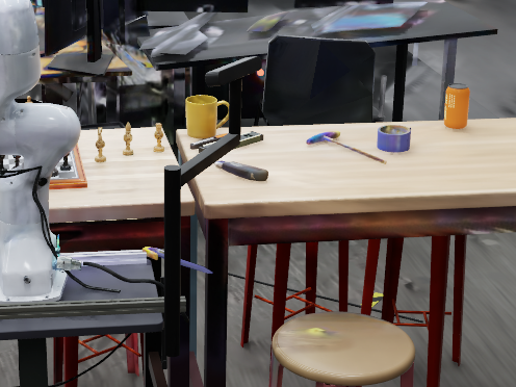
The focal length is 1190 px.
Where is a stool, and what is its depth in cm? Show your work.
Position in the image: (327, 343)
Edge pixels: (271, 358), (415, 358)
Size in the image = 415 - 271 = 144 px
True size: about 33.1 cm
Depth = focal length * true size / size in the image = 1190 * 33.1 / 144 = 273.5 cm
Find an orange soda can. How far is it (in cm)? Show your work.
Position in the image: (457, 117)
Edge pixels: (455, 128), (458, 83)
Size in the image = sqrt((458 - 455)^2 + (128 - 83)^2) = 45 px
True size: about 12.9 cm
Depth = focal length * true size / size in the image = 1190 * 12.9 / 45 = 341.1 cm
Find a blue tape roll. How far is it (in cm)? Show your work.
Position in the image: (402, 135)
Edge pixels: (376, 138), (410, 138)
Size in the image = 410 - 376 = 34 px
True size: about 9.1 cm
Depth = focal length * true size / size in the image = 1190 * 9.1 / 34 = 318.5 cm
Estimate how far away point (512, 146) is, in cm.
323.0
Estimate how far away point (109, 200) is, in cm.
283.3
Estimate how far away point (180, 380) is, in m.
3.01
